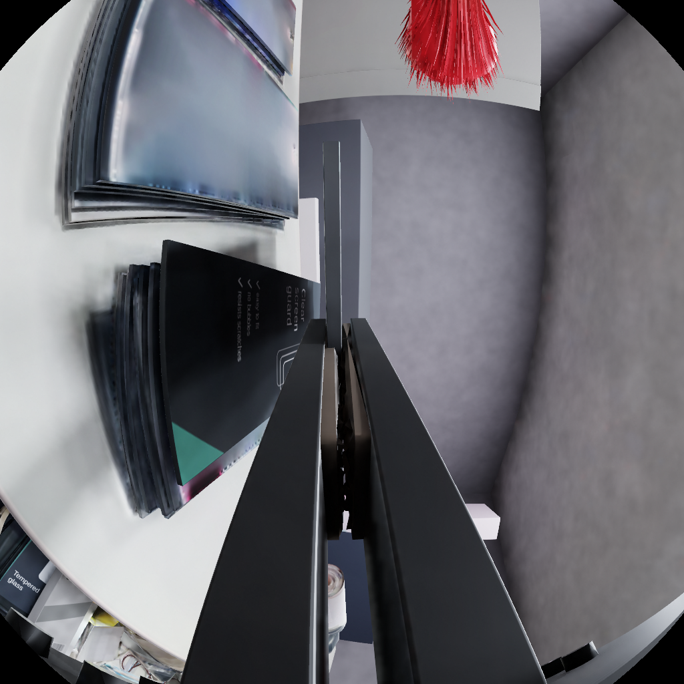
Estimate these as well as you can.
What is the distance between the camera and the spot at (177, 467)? The depth is 92 millimetres.
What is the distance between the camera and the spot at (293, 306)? The depth is 208 millimetres.
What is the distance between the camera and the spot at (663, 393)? The depth is 927 millimetres.
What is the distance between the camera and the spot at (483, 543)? The depth is 19 millimetres.
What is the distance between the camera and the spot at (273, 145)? The depth is 171 millimetres.
